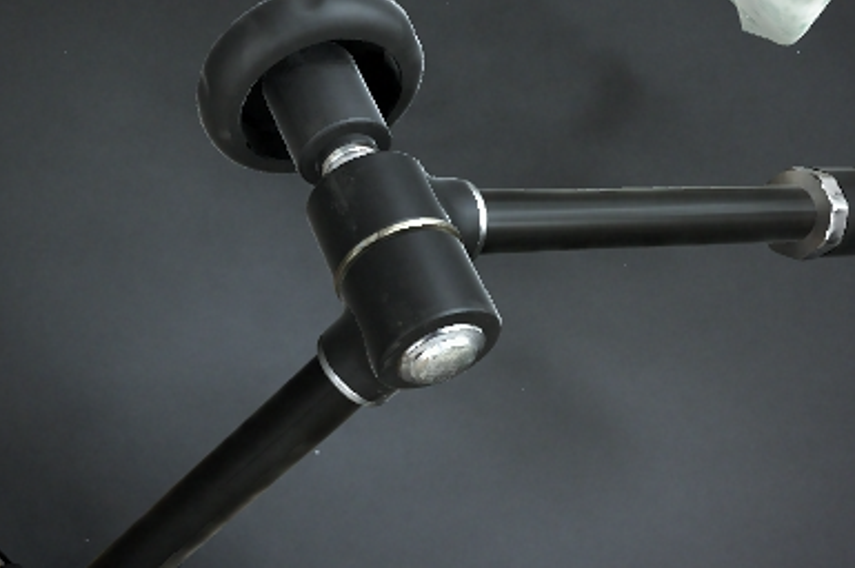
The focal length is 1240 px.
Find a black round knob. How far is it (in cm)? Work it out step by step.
Location: (267, 112)
Edge pixels: (206, 133), (415, 32)
Size in the image = sqrt((415 - 206)^2 + (133 - 32)^2) = 232 px
True size ≈ 7.0 cm
Distance from the camera = focal length * true size / size in the image = 1240 * 7.0 / 232 = 37.4 cm
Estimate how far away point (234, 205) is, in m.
0.600
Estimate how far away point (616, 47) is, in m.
0.665
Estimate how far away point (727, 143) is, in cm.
64.6
